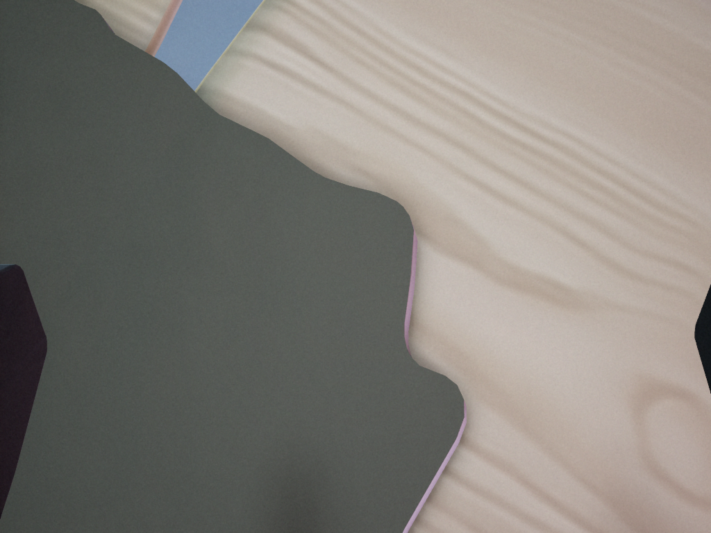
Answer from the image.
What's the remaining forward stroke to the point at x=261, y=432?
6.6 cm forward.
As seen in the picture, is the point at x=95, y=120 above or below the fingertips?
In the picture, the point at x=95, y=120 is above the fingertips.
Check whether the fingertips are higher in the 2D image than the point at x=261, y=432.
Yep.
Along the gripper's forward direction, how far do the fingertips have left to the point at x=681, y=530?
Close to 5.9 cm.
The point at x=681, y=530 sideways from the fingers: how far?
From here, 10.2 cm to the right.
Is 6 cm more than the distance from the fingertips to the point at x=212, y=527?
Nope
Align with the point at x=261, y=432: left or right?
Easy: left.
